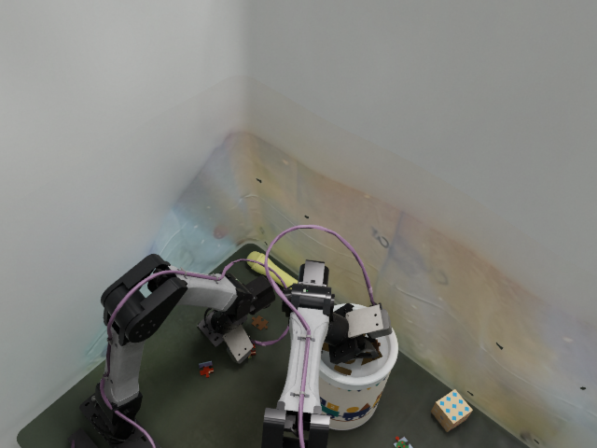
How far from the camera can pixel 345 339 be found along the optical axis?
1.038 m

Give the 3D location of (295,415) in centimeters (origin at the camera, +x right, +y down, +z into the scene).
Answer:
(-0.5, 27.0, 79.7)

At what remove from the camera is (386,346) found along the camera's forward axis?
1.133 meters

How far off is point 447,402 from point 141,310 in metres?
0.695

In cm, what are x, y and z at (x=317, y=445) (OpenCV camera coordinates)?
(2.6, 30.5, 77.7)

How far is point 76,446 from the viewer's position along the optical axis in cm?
116.7

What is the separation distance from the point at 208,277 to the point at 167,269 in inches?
3.78

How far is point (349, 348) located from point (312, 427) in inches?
10.64

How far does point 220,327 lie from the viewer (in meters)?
1.229

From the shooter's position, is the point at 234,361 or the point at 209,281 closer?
the point at 209,281

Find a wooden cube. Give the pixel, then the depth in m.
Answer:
[452,413], 1.207 m

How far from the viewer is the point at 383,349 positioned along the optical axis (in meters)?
1.129

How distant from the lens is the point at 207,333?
1.263 m

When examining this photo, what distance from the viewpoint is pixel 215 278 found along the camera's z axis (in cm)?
107.0

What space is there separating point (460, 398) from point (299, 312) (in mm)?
530

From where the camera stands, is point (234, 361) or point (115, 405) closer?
point (115, 405)

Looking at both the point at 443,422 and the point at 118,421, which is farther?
the point at 443,422

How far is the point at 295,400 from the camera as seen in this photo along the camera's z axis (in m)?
0.799
